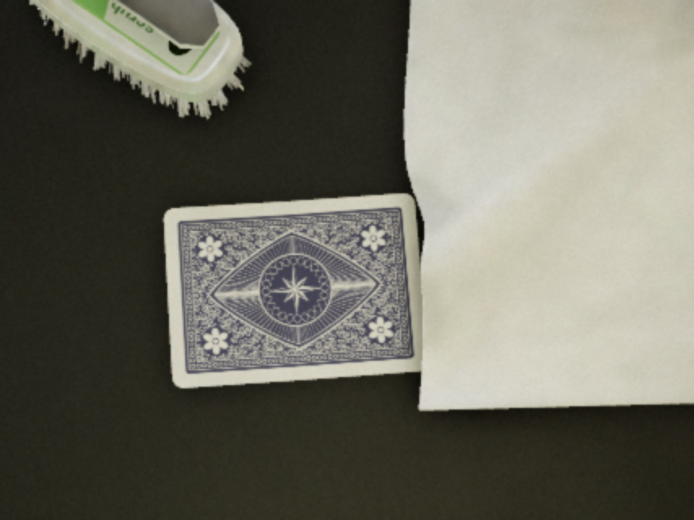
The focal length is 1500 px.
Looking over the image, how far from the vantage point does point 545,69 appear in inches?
20.94

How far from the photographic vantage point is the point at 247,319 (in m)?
0.517

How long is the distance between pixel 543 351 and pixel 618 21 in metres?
0.122

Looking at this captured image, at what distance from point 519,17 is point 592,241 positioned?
86mm

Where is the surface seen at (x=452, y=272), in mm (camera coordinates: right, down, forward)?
(36, 4, 507)

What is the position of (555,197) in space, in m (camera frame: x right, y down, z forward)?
(0.072, -0.022, 0.519)

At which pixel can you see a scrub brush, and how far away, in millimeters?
(189,54), 507 millimeters

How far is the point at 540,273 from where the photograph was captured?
0.517 meters

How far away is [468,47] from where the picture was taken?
0.535 metres

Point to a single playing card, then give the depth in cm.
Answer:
(268, 312), 51.8 cm

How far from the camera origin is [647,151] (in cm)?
52.5

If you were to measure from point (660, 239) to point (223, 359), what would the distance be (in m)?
0.157

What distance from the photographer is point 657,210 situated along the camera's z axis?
52.3 centimetres

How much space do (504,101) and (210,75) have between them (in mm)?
105

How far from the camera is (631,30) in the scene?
53.4 centimetres

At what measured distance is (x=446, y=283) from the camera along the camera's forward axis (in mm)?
506
